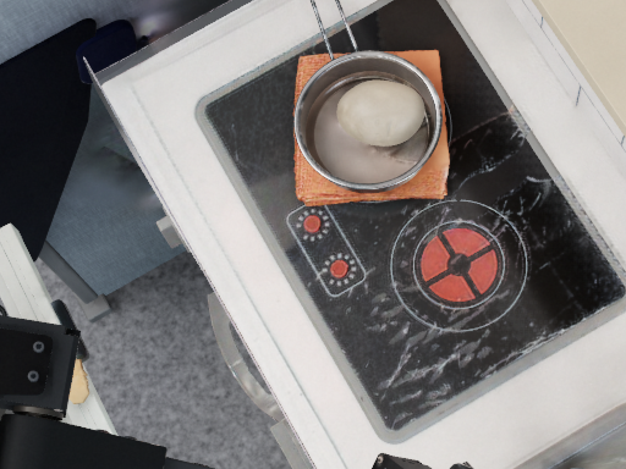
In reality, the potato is 0.059 m wide.
